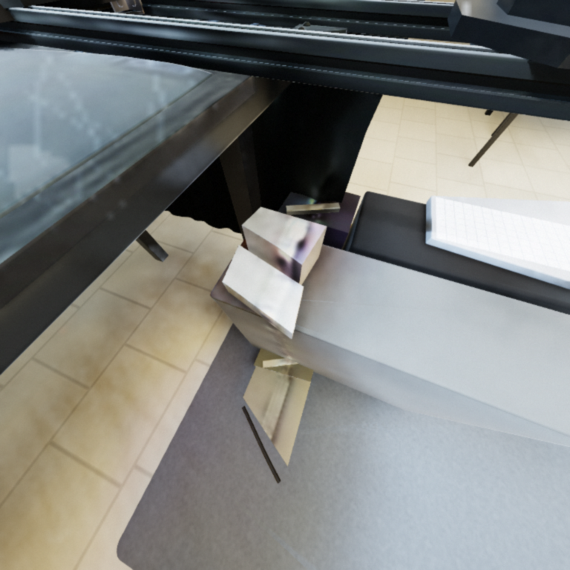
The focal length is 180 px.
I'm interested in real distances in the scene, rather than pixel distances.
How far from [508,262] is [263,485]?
0.860 metres

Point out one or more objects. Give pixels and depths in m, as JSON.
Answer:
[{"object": "white box", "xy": [272, 292], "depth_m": 0.290}]

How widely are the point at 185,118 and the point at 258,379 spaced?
762 millimetres

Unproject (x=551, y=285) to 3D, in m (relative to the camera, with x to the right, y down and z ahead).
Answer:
(0.498, 0.001, 0.343)

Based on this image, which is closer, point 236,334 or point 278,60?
point 278,60

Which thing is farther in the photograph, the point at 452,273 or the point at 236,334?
the point at 236,334

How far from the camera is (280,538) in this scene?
1.721ft

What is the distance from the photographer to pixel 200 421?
0.652 m

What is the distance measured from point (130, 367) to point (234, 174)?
0.844 meters

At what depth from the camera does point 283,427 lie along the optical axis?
0.640 metres

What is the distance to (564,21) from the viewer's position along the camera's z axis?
0.309ft

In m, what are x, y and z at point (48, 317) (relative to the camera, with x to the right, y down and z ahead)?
(-0.094, 0.013, 0.073)

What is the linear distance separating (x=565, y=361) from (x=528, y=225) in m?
0.275

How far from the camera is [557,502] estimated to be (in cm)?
56.0

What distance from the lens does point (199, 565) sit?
502mm

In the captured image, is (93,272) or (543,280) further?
(543,280)

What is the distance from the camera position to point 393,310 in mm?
319

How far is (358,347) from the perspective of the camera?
0.290m
